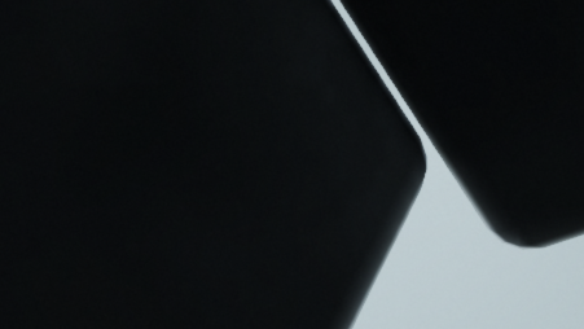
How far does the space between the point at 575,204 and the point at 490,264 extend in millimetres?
671

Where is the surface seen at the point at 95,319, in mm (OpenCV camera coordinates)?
(-65, 51, 371)

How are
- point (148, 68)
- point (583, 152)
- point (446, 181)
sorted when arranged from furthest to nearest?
point (446, 181), point (583, 152), point (148, 68)

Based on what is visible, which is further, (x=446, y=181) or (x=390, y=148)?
(x=446, y=181)

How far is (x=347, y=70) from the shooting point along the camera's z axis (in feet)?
1.82

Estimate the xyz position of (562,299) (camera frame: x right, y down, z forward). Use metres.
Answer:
(0.288, 0.144, 1.214)

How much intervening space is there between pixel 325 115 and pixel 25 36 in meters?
0.17

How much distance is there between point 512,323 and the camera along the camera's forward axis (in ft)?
4.12

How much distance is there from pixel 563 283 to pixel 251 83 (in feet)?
2.60

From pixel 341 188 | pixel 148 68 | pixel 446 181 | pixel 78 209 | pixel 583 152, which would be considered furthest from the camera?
pixel 446 181

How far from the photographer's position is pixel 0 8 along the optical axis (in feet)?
1.26

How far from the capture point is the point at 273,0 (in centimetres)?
52.3

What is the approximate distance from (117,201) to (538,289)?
2.924 feet

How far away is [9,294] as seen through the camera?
34.7 centimetres

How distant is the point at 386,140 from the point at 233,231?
0.14 m

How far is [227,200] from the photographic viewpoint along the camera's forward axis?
44.6cm

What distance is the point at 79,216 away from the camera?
0.38m

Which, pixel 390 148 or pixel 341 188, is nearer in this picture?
pixel 341 188

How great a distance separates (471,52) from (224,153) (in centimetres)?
15.0

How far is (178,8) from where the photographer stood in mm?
464

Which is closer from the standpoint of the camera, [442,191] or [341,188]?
[341,188]

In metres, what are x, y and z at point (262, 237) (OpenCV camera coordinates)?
(-0.012, 0.029, 0.455)

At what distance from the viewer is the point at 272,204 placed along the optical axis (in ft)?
1.54
